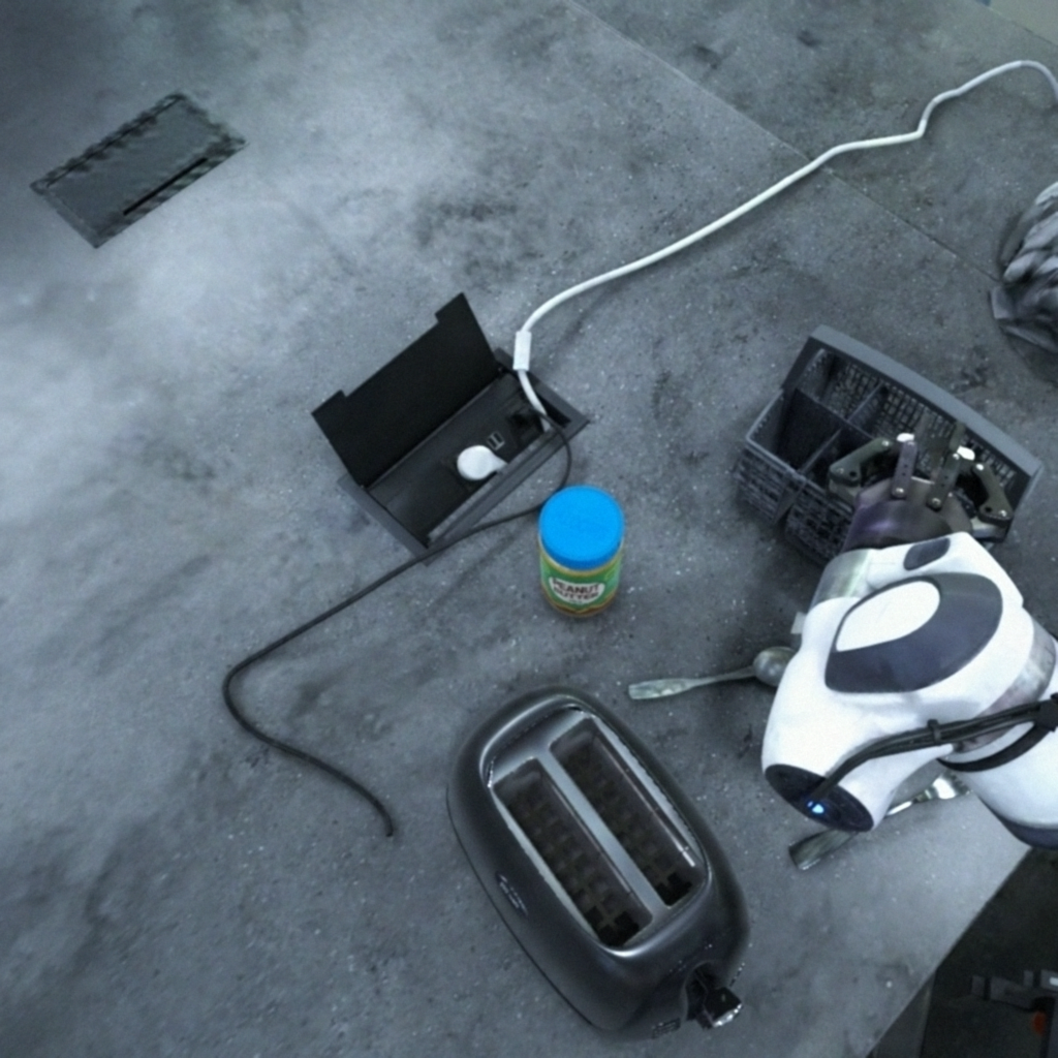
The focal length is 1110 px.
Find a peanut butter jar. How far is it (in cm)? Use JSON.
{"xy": [586, 590], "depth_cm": 98.4}
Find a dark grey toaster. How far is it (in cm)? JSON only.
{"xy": [537, 819], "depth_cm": 84.6}
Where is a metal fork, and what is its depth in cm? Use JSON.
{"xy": [805, 859], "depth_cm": 93.6}
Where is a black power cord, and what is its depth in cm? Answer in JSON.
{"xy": [524, 414], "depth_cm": 115.0}
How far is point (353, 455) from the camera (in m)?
1.106
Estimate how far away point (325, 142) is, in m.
1.328
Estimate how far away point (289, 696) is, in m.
1.019
